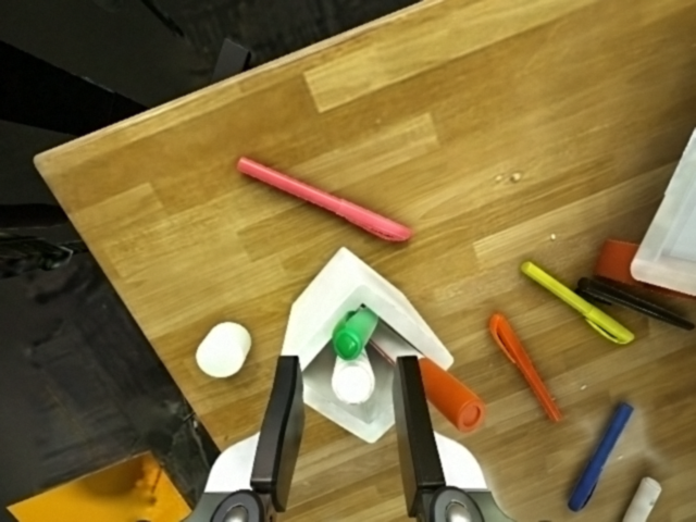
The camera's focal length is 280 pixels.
What is the depth value of the surface at (574, 235)? A rough figure will do. Spell it out.
twenty-four centimetres
Which of the pink marker near (313, 197) and the blue marker near (603, 450) is at the front, depth-wise?
the pink marker
Would the white marker near (642, 511) be more than 70 centimetres from the camera in this shot? Write 1 for yes and 0 for no.
0
So how far away from us is the surface at (635, 207) in this picture? A rough figure will do. Spell it out.
twenty-four centimetres
I'd like the distance from the camera to the surface at (567, 186). A rough figure will do. Spell it out.
twenty-three centimetres
For this image, determine the depth of the surface at (576, 8). A rough figure will do. Spell it out.
twenty centimetres
Give me the range from the camera to the surface at (635, 169). A rough figure will do. Spell it out.
twenty-four centimetres
is the surface at (51, 221) behind the surface at (374, 349) depth-wise
Write 1 for yes and 0 for no.
1
